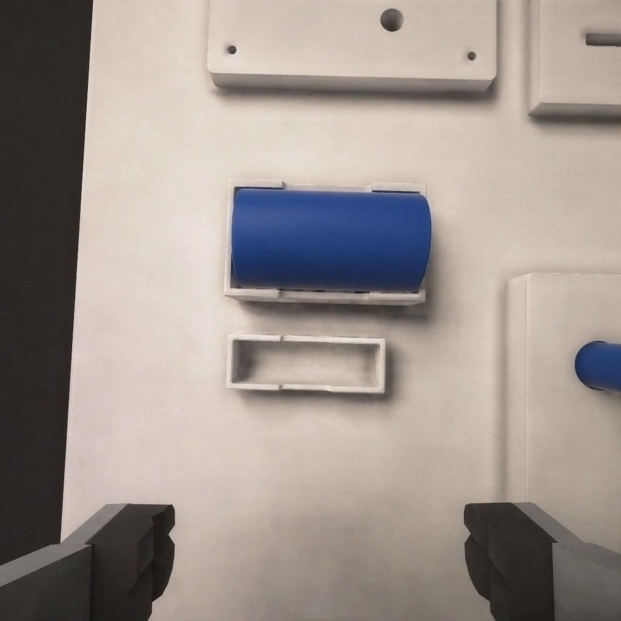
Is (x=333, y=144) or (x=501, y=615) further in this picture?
(x=333, y=144)

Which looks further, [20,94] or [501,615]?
[20,94]

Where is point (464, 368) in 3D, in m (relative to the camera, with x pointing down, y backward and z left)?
(0.022, -0.128, -0.059)

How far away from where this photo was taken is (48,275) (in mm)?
136

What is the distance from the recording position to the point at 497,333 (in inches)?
5.05

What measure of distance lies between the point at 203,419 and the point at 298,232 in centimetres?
8.0

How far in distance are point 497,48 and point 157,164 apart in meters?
0.142

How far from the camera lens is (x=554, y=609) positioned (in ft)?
0.199

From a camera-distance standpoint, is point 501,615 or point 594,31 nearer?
point 501,615

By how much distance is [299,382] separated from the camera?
0.121 meters

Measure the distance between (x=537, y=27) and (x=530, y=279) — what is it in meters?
0.098

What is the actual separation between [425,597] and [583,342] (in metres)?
0.108

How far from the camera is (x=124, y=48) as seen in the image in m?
0.134

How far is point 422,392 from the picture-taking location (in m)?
0.127

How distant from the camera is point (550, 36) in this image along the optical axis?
0.125 m

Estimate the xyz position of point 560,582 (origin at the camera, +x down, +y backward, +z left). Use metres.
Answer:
(0.049, -0.060, -0.045)

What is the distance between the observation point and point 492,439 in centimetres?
12.7
